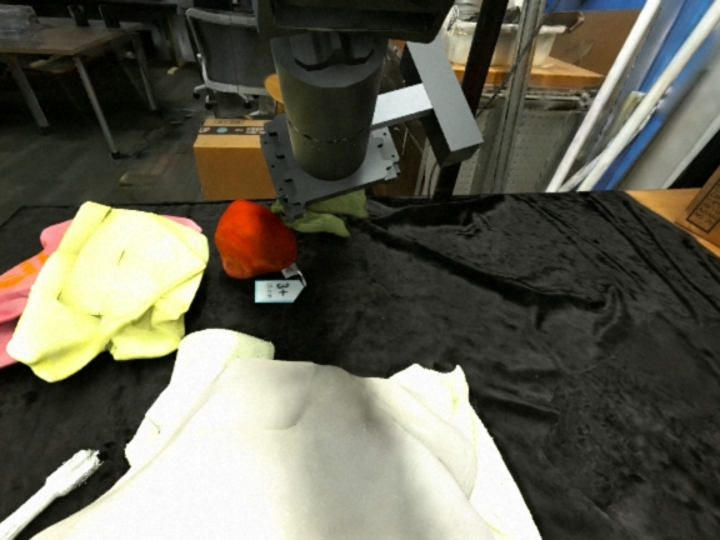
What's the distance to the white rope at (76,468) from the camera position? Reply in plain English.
Relative to the camera, the white rope at (76,468) sits at a depth of 22.2 cm.
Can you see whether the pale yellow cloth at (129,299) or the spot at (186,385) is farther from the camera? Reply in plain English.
Of the pair the pale yellow cloth at (129,299) and the spot at (186,385), the one farther out is the pale yellow cloth at (129,299).
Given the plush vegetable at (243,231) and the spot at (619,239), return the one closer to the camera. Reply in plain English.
In the comparison between the plush vegetable at (243,231) and the spot at (619,239), the closer to the camera is the plush vegetable at (243,231).
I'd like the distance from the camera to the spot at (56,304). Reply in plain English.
The estimated depth of the spot at (56,304) from the camera is 25.7 cm.
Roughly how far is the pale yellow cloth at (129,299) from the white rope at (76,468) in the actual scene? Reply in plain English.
The segment joining the pale yellow cloth at (129,299) and the white rope at (76,468) has a length of 12.0 cm.
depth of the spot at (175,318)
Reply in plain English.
In camera coordinates, the spot at (175,318) has a depth of 29.1 cm.
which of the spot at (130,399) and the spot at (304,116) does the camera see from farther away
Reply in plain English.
Comparing how far the spot at (130,399) and the spot at (304,116) are from the camera, the farther is the spot at (130,399).
